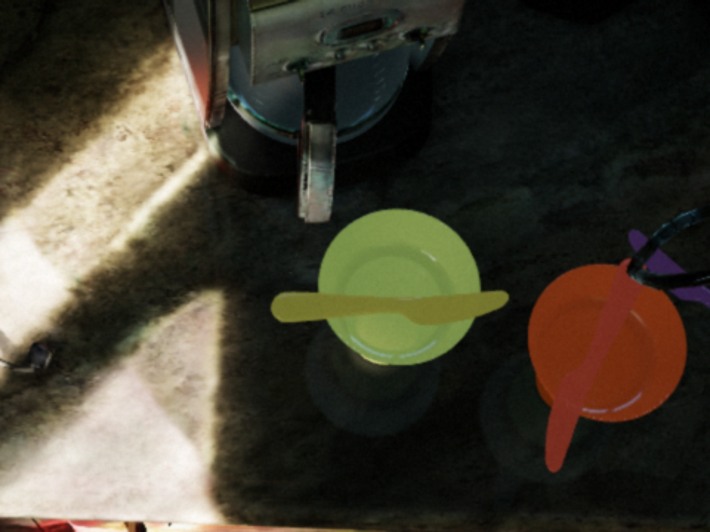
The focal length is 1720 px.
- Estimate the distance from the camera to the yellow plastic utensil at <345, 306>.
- roughly 126 cm
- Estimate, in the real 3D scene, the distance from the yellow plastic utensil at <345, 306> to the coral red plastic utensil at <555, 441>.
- roughly 18 cm
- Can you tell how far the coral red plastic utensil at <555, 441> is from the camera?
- roughly 124 cm
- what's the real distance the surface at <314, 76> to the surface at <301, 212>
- roughly 15 cm
